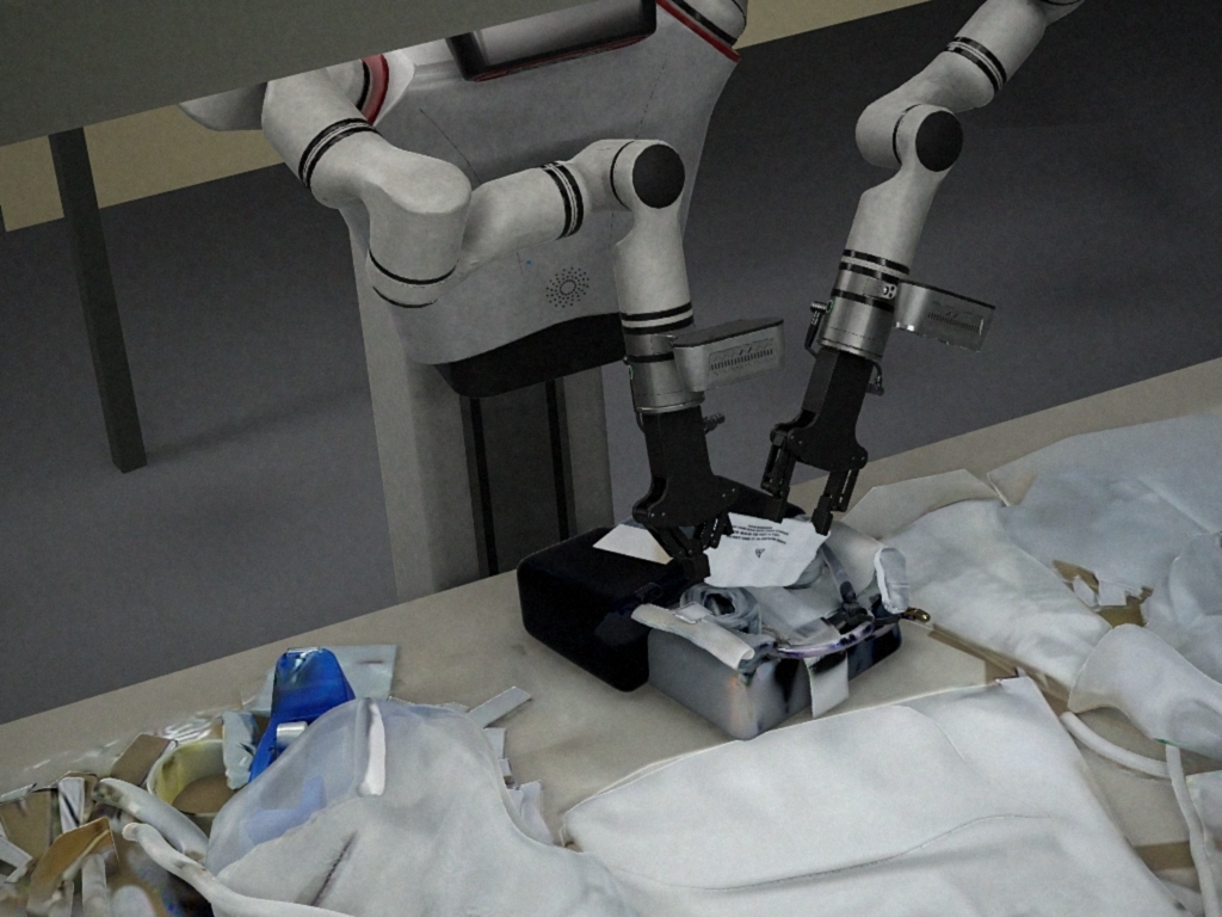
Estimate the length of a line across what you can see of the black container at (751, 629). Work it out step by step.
Actual size ≈ 32.3 cm
Endpoints: (524, 625), (900, 632)
Size in pixels = √((900 - 524)² + (632 - 625)²) = 376 px
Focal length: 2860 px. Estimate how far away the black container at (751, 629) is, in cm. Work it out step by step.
Distance from the camera = focal length × actual size / size in pixels = 2860 × 32.3 / 376 = 245.7 cm
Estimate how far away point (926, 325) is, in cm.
230.1
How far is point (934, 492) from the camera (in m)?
2.61
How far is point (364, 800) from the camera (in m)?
2.14
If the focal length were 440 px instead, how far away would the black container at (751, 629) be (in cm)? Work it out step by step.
Distance from the camera = focal length × actual size / size in pixels = 440 × 32.3 / 376 = 37.8 cm
